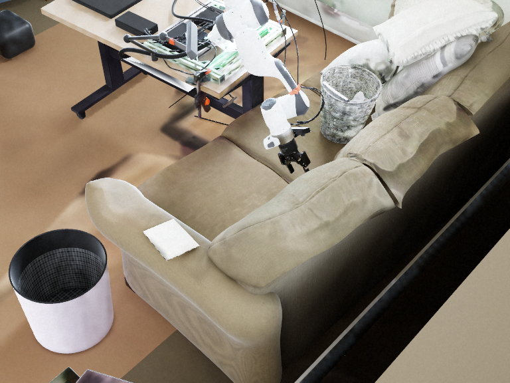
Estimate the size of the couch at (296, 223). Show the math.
Physical span ≈ 66.1 cm
Opposite edges: (221, 271), (374, 174)
Apparent span = √((374 - 221)² + (271 - 174)²) = 181 px
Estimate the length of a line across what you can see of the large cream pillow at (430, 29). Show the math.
Physical span ≈ 48.6 cm
Opposite edges: (384, 43), (493, 10)
Apparent span = √((493 - 384)² + (43 - 10)²) = 114 px
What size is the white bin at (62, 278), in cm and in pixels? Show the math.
Physical span ≈ 52.7 cm
Opposite edges: (53, 230), (67, 352)
Apparent span = √((67 - 53)² + (352 - 230)²) = 123 px
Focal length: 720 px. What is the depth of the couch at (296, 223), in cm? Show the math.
Distance from the camera = focal length × physical span / apparent span = 720 × 66.1 / 181 = 262.9 cm
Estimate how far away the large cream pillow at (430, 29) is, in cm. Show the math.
Distance from the camera = focal length × physical span / apparent span = 720 × 48.6 / 114 = 306.9 cm
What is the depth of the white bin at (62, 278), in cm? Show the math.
Distance from the camera = focal length × physical span / apparent span = 720 × 52.7 / 123 = 308.5 cm
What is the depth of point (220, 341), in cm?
271.6
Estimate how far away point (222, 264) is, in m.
2.416
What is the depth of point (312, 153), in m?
3.238
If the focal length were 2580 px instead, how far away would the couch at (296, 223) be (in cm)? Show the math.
Distance from the camera = focal length × physical span / apparent span = 2580 × 66.1 / 181 = 942.2 cm
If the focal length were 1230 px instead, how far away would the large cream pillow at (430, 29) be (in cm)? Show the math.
Distance from the camera = focal length × physical span / apparent span = 1230 × 48.6 / 114 = 524.4 cm
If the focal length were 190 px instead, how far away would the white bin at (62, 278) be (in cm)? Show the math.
Distance from the camera = focal length × physical span / apparent span = 190 × 52.7 / 123 = 81.4 cm
